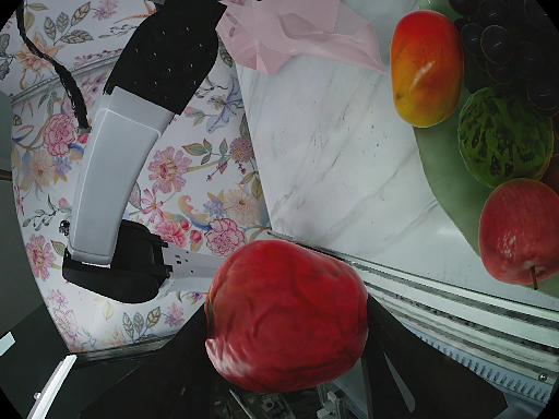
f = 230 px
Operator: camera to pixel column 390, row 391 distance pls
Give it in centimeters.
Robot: 6.6 cm
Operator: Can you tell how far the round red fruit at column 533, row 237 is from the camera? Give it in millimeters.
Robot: 55 mm
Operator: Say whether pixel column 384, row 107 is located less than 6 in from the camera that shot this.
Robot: No
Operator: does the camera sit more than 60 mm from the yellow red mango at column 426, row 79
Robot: Yes
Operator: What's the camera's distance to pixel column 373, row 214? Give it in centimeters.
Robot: 29.7 cm
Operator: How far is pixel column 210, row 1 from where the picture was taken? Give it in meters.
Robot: 0.086 m
